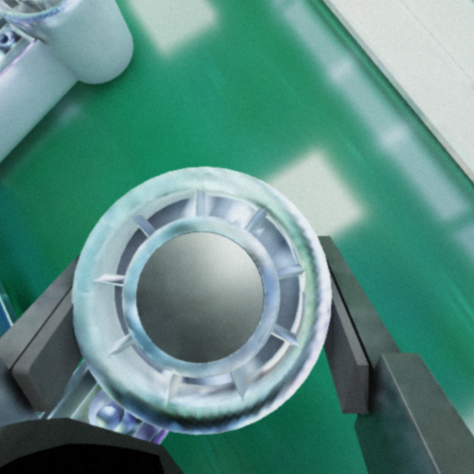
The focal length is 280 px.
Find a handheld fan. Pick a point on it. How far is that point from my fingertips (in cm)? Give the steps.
Where the fingertips would meet: at (213, 258), depth: about 9.1 cm
Handheld fan: at (163, 281), depth: about 6.3 cm
Forward = object depth - fingertip depth = 6.3 - 9.1 = -2.8 cm
Right of the fingertips: about -0.9 cm
Down from the fingertips: about 0.1 cm
Distance = sqrt(forward^2 + right^2 + down^2) = sqrt((-2.8)^2 + (-0.9)^2 + 0.1^2) = 2.9 cm
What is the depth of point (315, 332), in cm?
6.3
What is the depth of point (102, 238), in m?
0.066
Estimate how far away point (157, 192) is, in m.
0.067
